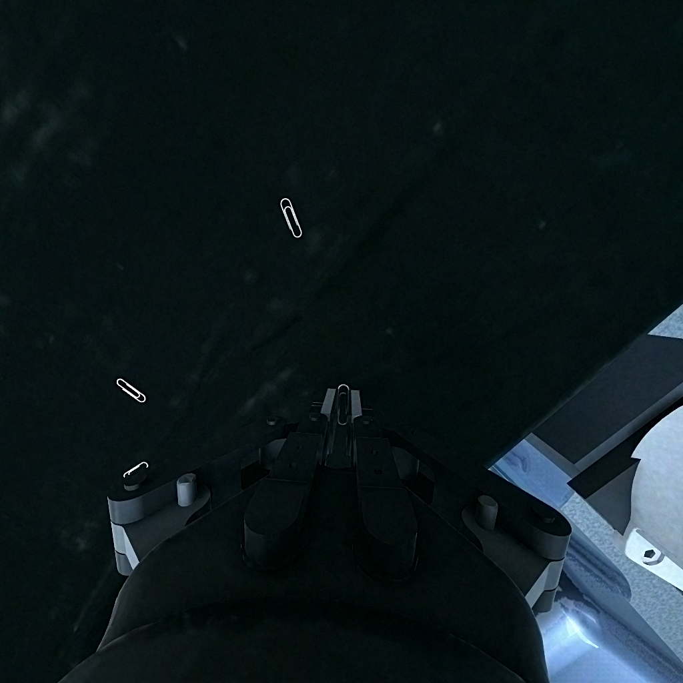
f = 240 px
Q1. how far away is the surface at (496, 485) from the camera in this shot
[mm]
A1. Its depth is about 77 millimetres.

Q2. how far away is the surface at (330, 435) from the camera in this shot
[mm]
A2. Its depth is about 122 millimetres.

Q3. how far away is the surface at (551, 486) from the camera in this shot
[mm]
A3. Its depth is about 631 millimetres.

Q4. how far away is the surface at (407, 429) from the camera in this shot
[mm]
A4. Its depth is about 104 millimetres.

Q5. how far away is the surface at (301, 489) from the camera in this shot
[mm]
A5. Its depth is about 61 millimetres.

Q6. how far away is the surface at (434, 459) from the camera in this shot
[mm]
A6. Its depth is about 88 millimetres.

